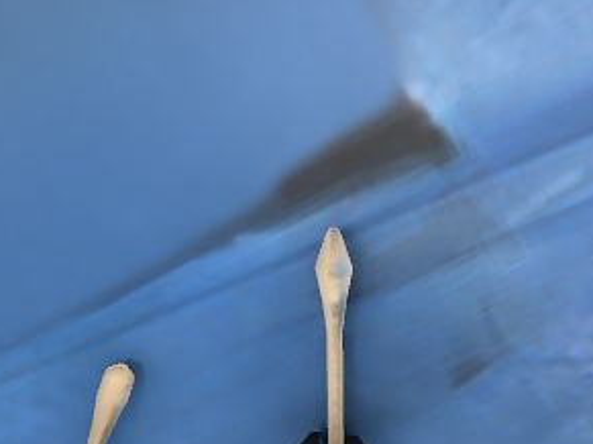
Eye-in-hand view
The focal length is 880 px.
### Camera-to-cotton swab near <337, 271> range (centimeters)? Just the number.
11.9

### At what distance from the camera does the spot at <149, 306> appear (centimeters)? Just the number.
12.8

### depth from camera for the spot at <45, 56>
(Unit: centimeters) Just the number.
11.6

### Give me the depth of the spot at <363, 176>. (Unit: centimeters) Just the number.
12.0

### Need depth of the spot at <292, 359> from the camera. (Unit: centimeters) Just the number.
13.0

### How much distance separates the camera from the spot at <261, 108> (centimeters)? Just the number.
11.7

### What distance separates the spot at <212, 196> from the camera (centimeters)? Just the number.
12.2

